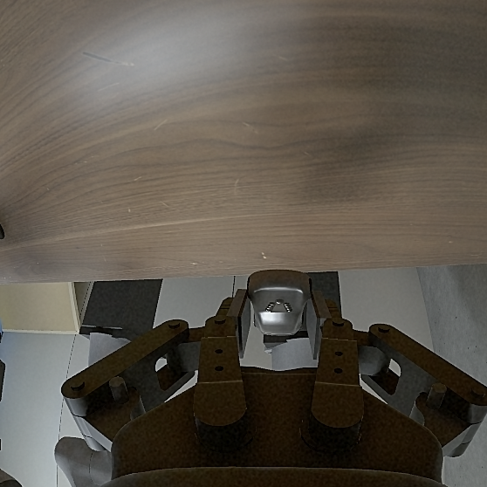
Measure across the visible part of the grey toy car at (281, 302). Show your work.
Actual span ≈ 2.9 cm
Opposite edges: (251, 302), (306, 302)
Span in the image = 306 − 251 = 55 px
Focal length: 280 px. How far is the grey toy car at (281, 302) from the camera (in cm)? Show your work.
Distance from the camera = focal length × actual span ÷ span in the image = 280 × 2.9 ÷ 55 = 14.8 cm
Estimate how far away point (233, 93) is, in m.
0.150
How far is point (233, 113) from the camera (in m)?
0.162
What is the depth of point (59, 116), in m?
0.145
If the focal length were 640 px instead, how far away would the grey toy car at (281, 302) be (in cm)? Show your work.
Distance from the camera = focal length × actual span ÷ span in the image = 640 × 2.9 ÷ 55 = 33.7 cm
